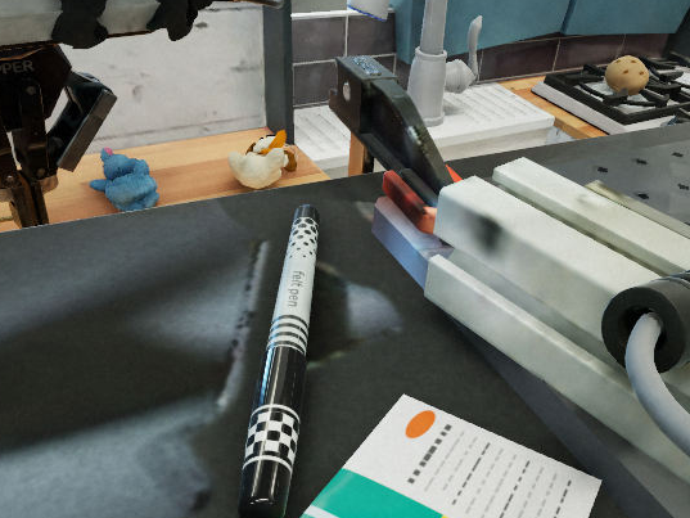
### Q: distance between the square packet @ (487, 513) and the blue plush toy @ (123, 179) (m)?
About 0.463 m

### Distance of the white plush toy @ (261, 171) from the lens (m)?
About 0.574 m

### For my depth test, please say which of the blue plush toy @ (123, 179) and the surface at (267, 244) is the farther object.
The blue plush toy @ (123, 179)

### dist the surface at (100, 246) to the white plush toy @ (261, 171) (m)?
About 0.337 m

